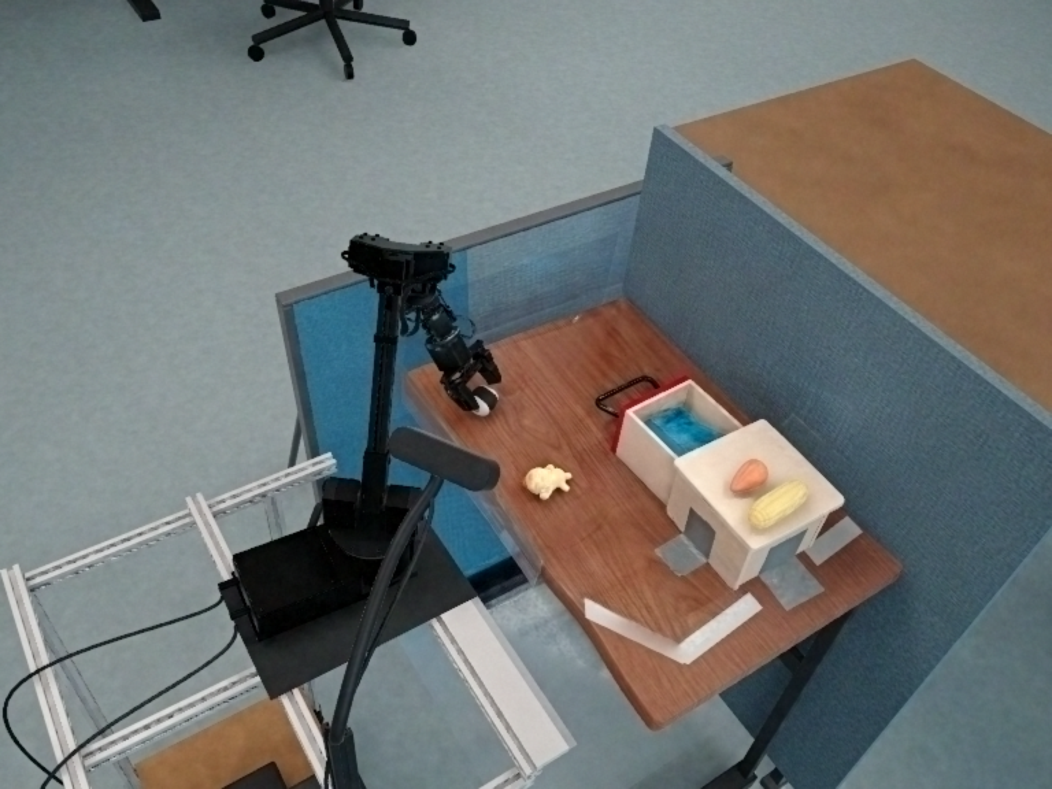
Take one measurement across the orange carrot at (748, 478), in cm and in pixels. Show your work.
Actual size: about 5.0 cm
Endpoints: (734, 493), (764, 463)
Size in pixels = sqrt((764 - 734)^2 + (493 - 463)^2) = 42 px
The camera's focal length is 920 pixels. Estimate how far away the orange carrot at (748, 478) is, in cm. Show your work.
Distance from the camera = focal length * actual size / size in pixels = 920 * 5.0 / 42 = 109.5 cm
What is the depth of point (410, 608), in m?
1.04
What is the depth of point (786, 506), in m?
1.05
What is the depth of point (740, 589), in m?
1.12
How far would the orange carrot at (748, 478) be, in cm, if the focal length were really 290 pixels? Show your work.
Distance from the camera = focal length * actual size / size in pixels = 290 * 5.0 / 42 = 34.5 cm
